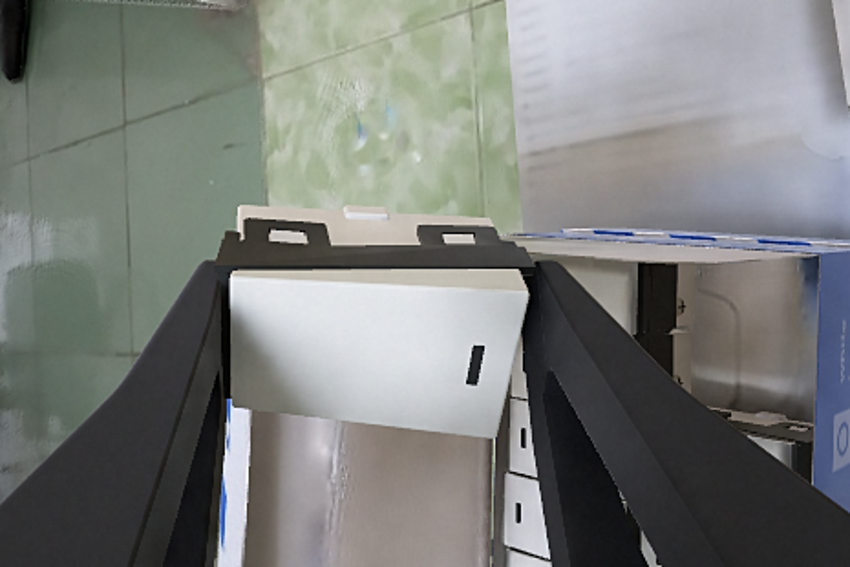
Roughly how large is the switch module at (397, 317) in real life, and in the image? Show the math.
Physical span ≈ 3.8 cm
Opposite edges: (221, 296), (520, 332)
Apparent span = √((520 − 221)² + (332 − 296)²) = 301 px
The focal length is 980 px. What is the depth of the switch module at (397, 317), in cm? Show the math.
Depth = focal length × physical span / apparent span = 980 × 3.8 / 301 = 12.4 cm
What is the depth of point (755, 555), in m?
0.078
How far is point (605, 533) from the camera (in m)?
0.120
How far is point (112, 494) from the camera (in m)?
0.085
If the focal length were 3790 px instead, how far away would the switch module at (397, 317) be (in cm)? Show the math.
Depth = focal length × physical span / apparent span = 3790 × 3.8 / 301 = 47.8 cm
